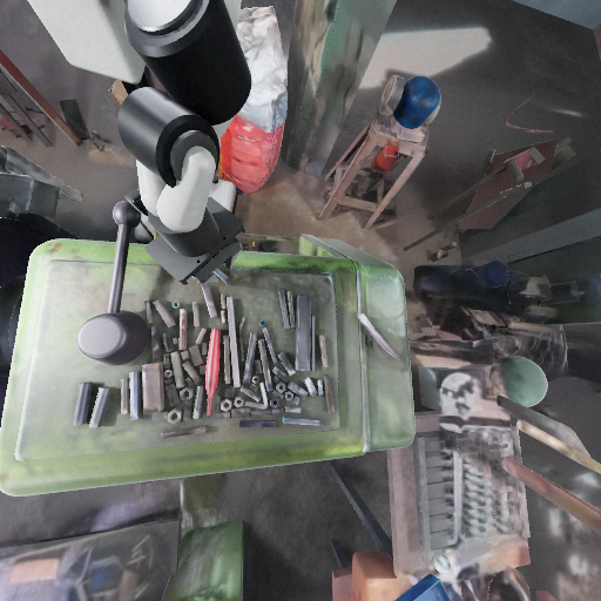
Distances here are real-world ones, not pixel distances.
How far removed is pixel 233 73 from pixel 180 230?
0.419 feet

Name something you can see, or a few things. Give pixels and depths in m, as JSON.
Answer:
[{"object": "dark steel bar", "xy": [303, 326], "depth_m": 0.392}, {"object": "bench grinder", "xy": [416, 114], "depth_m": 0.992}, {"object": "pale green tray", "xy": [149, 461], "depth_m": 0.346}, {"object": "headstock lever", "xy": [116, 346], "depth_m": 0.307}, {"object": "small steel offcut", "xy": [80, 413], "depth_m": 0.317}]

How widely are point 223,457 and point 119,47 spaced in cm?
89.1

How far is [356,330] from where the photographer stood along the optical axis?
44.4 centimetres

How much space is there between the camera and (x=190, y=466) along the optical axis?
0.359 meters

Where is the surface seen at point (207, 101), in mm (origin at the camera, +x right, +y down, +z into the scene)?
(-67, -142, 168)

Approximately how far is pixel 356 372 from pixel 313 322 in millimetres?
127

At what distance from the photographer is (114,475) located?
33.8 centimetres

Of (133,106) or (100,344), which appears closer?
(133,106)

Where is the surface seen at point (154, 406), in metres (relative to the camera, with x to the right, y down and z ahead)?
(-0.207, 0.150, 0.333)

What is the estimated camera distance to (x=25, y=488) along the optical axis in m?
0.317

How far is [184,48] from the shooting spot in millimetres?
137

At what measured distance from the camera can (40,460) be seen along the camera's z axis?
1.051ft

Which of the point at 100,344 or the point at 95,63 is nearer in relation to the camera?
the point at 100,344

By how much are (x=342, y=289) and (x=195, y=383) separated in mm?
296

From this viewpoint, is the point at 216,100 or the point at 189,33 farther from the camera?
the point at 216,100

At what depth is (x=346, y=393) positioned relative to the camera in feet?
1.386

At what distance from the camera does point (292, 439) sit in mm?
392
